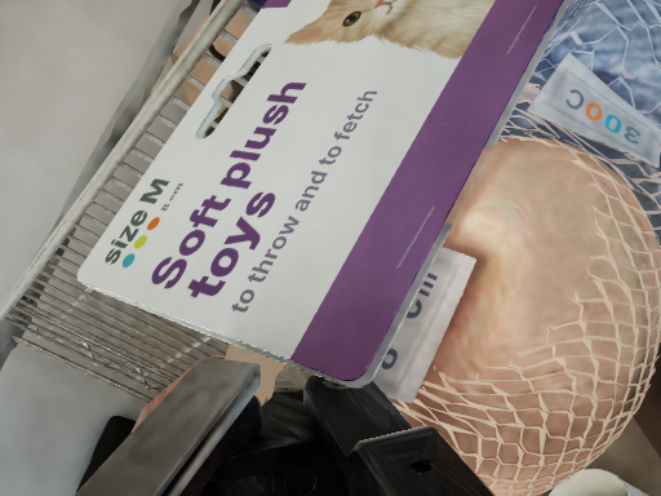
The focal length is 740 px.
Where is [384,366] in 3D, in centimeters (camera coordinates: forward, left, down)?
(12.1, -0.9, 1.9)

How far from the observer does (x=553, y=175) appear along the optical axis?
4.65 inches

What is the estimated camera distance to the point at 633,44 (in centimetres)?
13.5

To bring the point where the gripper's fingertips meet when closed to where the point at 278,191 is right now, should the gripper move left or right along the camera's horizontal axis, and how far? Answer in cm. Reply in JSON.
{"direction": "left", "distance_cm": 4.6}

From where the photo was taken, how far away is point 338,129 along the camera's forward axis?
144 mm

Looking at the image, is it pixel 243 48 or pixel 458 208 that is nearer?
pixel 458 208

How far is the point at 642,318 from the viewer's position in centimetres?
12.2

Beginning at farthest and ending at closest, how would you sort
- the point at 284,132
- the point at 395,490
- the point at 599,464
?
1. the point at 599,464
2. the point at 284,132
3. the point at 395,490

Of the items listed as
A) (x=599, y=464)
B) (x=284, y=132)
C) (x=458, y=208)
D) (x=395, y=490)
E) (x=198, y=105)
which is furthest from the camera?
(x=599, y=464)

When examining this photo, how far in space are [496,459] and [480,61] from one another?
71mm

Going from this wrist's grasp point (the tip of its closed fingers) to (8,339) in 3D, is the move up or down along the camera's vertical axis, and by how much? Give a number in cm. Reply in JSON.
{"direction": "down", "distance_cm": 7.1}

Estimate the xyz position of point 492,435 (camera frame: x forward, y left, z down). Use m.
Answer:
(0.119, -0.026, 0.030)

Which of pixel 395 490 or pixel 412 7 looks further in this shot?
pixel 412 7

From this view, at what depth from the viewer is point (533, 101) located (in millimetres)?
132

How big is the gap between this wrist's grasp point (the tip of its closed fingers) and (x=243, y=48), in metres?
0.087

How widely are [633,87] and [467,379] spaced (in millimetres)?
66

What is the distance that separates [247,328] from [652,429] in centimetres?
8.0

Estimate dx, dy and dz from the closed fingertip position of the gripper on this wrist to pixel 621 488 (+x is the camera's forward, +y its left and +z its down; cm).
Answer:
(14.8, -8.8, 8.4)

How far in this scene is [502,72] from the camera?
135 mm

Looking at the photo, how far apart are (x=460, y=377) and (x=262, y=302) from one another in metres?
0.036

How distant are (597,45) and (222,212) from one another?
0.077 meters

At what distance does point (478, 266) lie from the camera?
0.400 ft

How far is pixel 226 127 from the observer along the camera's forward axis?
0.160 m

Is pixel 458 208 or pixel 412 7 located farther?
pixel 412 7

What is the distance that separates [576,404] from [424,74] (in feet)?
0.218

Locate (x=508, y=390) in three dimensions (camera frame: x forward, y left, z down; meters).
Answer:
(0.114, -0.027, 0.022)

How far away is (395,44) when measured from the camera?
0.151m
